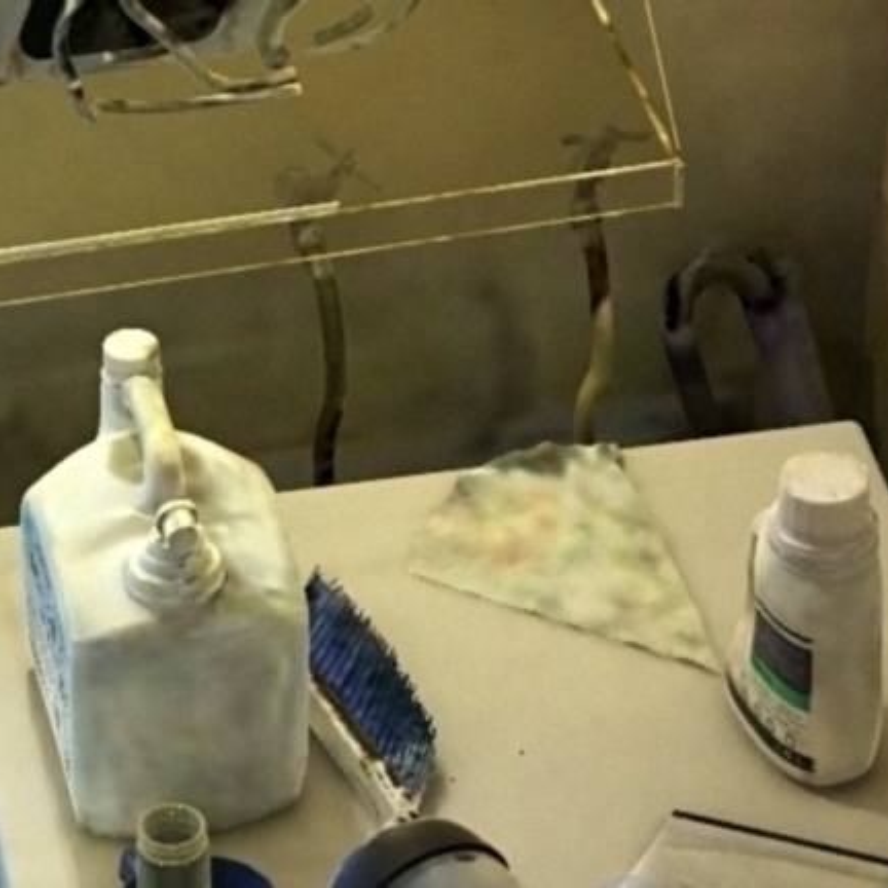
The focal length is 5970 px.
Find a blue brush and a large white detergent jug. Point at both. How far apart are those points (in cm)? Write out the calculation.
Blue brush: pixel (373, 697), depth ≈ 401.2 cm
Large white detergent jug: pixel (218, 689), depth ≈ 386.9 cm
Offset in the image plane ≈ 10.5 cm
Depth offset = 401.2 − 386.9 = 14.3 cm
Total distance = √(offset in the image plane² + depth offset²) = √(10.5² + 14.3²) = 17.7 cm
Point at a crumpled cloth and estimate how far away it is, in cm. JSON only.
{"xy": [584, 558], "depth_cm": 416.4}
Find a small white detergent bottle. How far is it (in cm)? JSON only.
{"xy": [808, 627], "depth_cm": 390.1}
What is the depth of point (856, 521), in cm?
387.2
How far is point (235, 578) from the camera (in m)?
3.858
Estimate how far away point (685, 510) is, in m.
4.218
